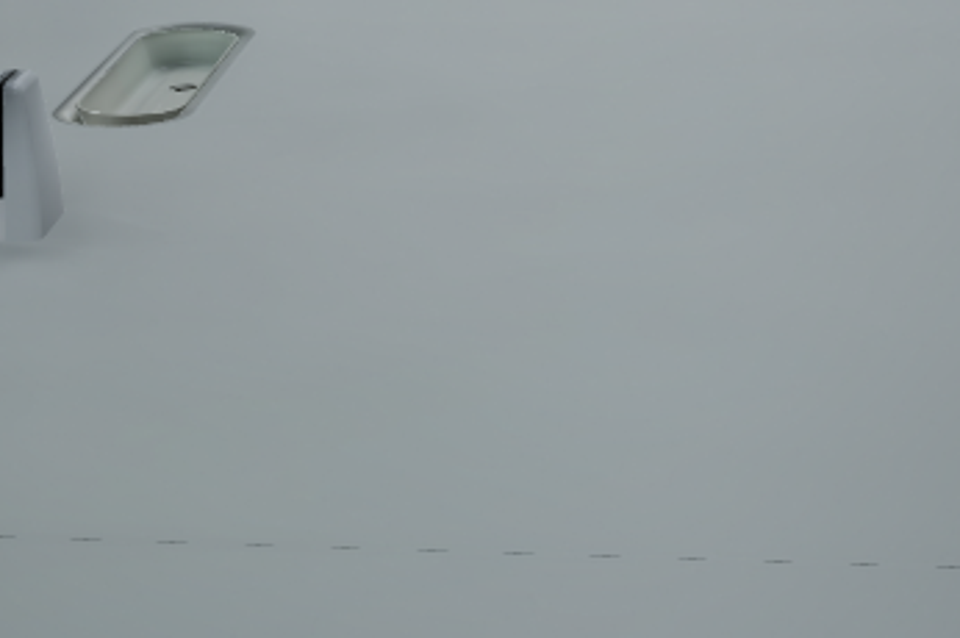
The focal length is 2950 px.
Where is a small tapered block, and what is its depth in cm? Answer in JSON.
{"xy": [23, 192], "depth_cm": 112.7}
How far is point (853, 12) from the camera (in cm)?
152.8
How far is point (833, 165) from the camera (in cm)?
121.7
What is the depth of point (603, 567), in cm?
79.5
